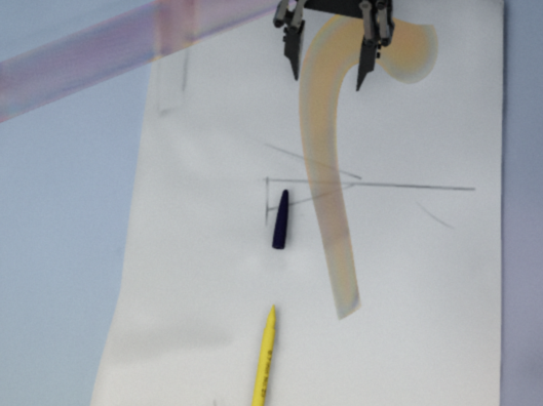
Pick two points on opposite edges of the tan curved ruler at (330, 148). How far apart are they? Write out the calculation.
Real span ≈ 23.4 cm
Endpoints: (329, 275), (332, 17)
Span in pixels = √((332 − 329)² + (275 − 17)²) = 258 px
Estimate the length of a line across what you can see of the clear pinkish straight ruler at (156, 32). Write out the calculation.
Real span ≈ 5.1 cm
Endpoints: (145, 4), (166, 55)
Span in pixels = √((166 − 145)² + (55 − 4)²) = 55 px
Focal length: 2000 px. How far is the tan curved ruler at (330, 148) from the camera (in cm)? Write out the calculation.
Distance from the camera = focal length × real span / span in pixels = 2000 × 23.4 / 258 = 181.4 cm
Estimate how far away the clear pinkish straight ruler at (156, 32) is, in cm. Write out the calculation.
Distance from the camera = focal length × real span / span in pixels = 2000 × 5.1 / 55 = 185.5 cm
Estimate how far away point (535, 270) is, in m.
1.715
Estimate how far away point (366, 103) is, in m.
1.754
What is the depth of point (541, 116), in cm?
175.4
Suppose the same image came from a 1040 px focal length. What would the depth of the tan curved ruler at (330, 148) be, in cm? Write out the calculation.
Distance from the camera = focal length × real span / span in pixels = 1040 × 23.4 / 258 = 94.3 cm
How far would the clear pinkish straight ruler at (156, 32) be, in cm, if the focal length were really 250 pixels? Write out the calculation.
Distance from the camera = focal length × real span / span in pixels = 250 × 5.1 / 55 = 23.2 cm
